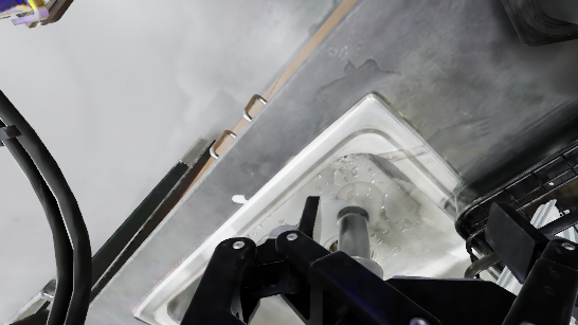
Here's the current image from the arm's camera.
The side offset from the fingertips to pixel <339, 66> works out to 0.04 metres left.
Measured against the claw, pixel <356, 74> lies left.
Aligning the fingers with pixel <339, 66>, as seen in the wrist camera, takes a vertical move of 0.07 metres up.
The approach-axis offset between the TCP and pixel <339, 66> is 0.15 metres.
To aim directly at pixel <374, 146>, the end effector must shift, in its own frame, down.
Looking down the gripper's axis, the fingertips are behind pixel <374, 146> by 0.16 metres.
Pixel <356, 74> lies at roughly 0.29 metres from the camera.
